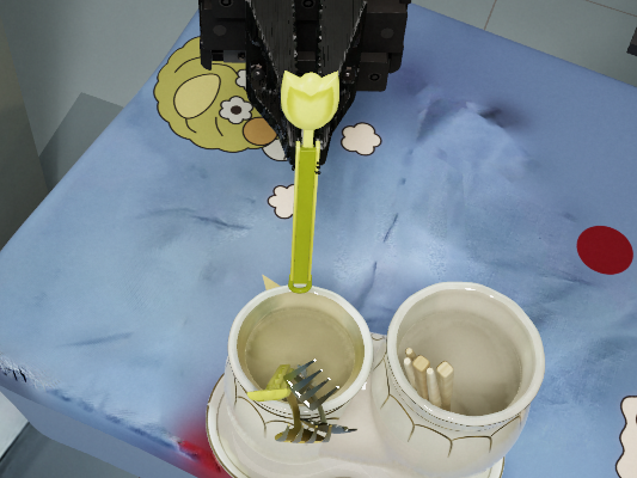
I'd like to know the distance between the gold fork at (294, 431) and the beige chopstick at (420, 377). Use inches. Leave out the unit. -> 3.1
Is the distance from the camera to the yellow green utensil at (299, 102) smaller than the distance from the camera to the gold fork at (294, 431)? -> yes
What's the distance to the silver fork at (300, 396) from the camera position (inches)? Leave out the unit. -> 20.8
